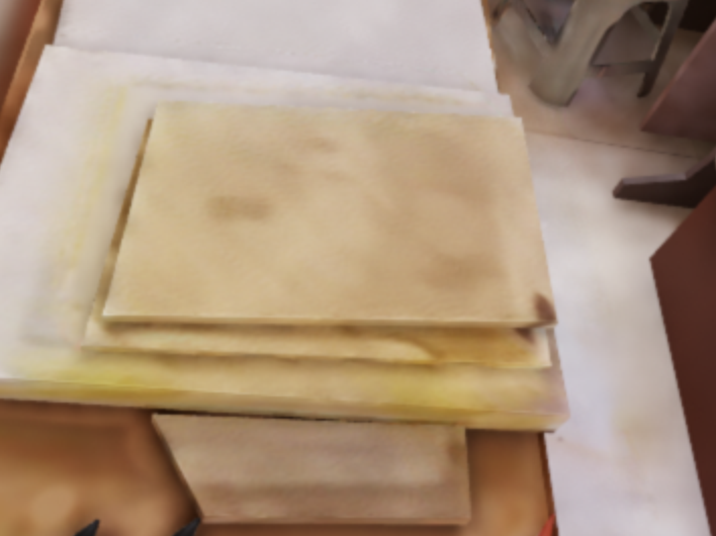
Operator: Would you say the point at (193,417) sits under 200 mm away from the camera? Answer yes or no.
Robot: no
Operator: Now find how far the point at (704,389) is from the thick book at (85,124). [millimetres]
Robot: They're about 1043 mm apart.
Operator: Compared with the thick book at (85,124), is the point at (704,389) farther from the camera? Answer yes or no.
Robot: yes
